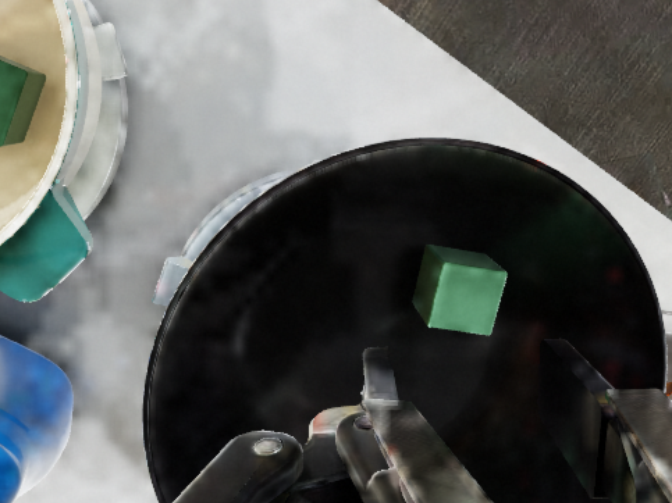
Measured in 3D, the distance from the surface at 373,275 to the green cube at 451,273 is 3.6 cm.
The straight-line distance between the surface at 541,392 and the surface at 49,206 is 14.2 cm.
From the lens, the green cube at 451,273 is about 23.1 cm away.
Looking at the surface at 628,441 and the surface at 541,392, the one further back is the surface at 541,392.
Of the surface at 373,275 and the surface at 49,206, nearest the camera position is the surface at 49,206.
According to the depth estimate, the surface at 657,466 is 9.0 cm from the camera.
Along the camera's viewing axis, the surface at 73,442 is 28.3 cm out.
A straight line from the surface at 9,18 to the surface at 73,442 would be 17.4 cm long.
